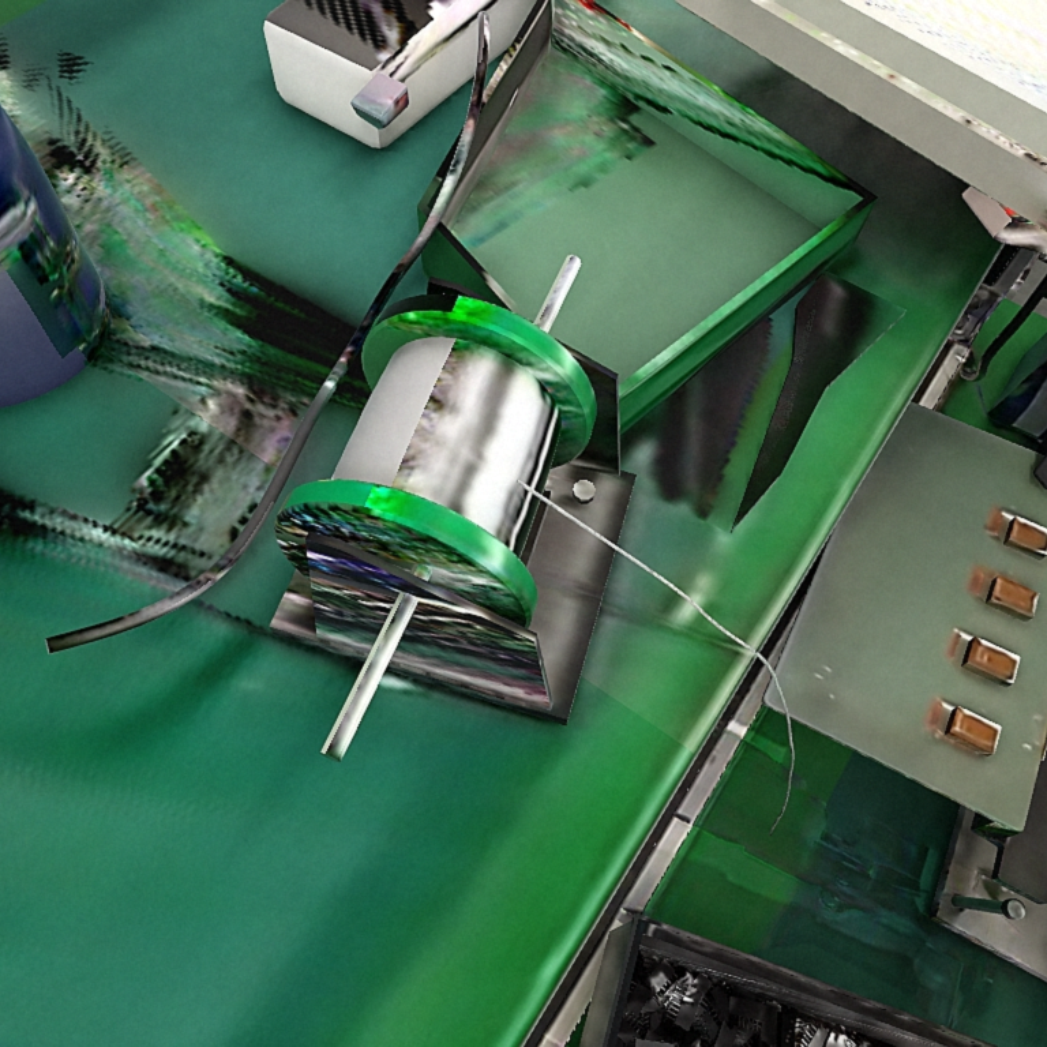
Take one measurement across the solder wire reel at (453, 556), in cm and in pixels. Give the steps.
Physical size ≈ 10.8 cm
Endpoints: (411, 297), (476, 697)
Size in the image = sqrt((476 - 411)^2 + (697 - 297)^2) = 405 px
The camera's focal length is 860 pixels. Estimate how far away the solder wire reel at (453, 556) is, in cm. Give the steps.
Depth = focal length * physical size / size in the image = 860 * 10.8 / 405 = 22.9 cm
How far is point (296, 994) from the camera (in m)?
0.209
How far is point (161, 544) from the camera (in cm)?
26.4
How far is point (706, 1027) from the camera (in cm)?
47.8
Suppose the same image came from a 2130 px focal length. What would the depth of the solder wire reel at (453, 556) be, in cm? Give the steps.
Depth = focal length * physical size / size in the image = 2130 * 10.8 / 405 = 56.8 cm
